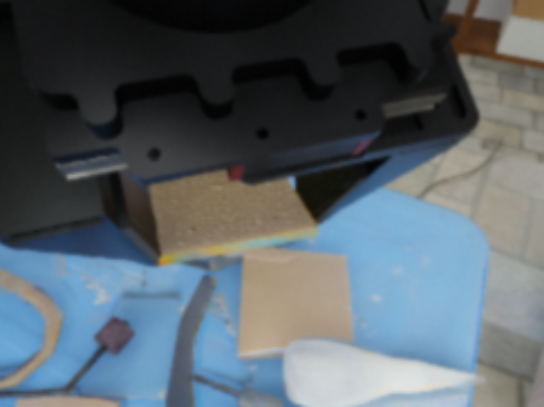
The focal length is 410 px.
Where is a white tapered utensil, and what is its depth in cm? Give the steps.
Position in the image: (325, 365)
Edge pixels: (282, 373), (447, 373)
Apparent span = 447 - 282 = 165 px
True span ≈ 7.8 cm
Depth = focal length * true span / apparent span = 410 * 7.8 / 165 = 19.4 cm
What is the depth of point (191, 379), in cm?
20.1
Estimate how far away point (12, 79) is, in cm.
8.9
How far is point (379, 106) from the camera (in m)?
0.08
